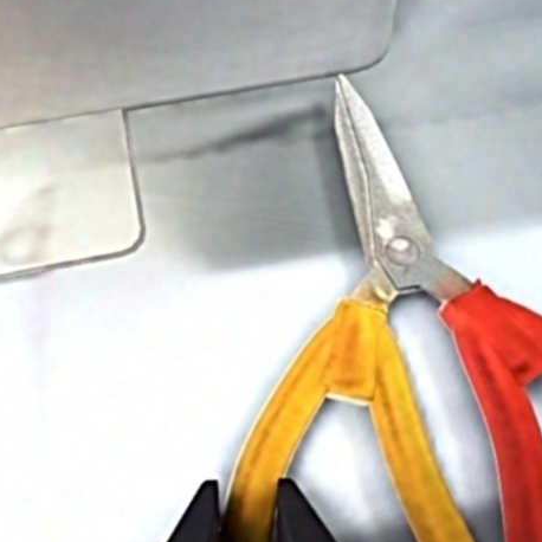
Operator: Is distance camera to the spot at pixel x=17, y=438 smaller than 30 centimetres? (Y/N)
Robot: Y
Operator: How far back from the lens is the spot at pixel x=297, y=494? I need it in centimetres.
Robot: 9.3 centimetres
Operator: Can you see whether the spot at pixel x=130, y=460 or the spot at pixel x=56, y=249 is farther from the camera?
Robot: the spot at pixel x=56, y=249
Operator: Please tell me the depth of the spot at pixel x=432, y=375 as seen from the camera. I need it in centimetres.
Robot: 12.6 centimetres
